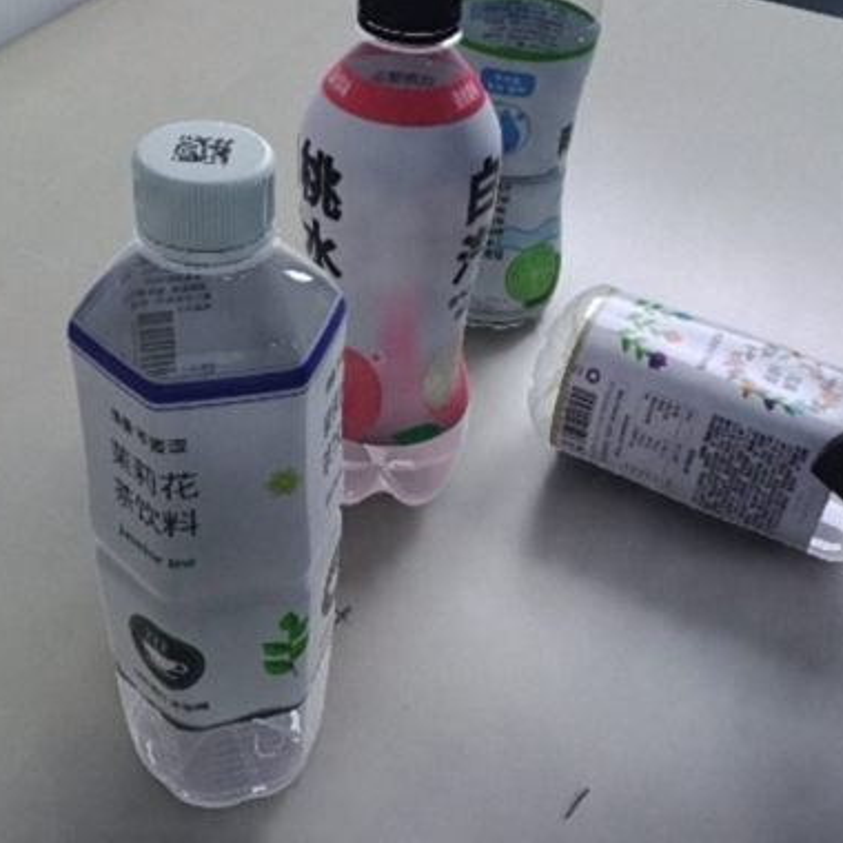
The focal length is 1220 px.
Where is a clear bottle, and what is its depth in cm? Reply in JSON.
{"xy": [178, 398], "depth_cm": 26.4}
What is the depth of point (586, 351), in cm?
47.2
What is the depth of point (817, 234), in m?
0.681
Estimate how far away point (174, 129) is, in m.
0.267
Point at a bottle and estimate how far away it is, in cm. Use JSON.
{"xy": [682, 433], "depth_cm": 46.3}
